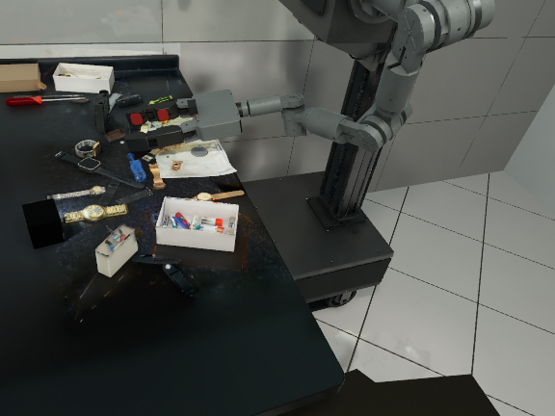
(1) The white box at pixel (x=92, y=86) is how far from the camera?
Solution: 139.2 centimeters
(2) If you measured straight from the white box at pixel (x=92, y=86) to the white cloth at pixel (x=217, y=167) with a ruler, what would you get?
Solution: 52.9 centimeters
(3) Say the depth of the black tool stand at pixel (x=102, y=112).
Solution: 121.4 centimeters
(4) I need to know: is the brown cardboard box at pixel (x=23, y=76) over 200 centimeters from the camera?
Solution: no
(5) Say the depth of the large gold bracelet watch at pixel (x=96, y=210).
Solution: 100.8 centimeters
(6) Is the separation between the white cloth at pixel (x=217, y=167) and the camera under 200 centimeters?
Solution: yes
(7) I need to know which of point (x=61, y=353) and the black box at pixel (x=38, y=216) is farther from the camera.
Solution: the black box at pixel (x=38, y=216)
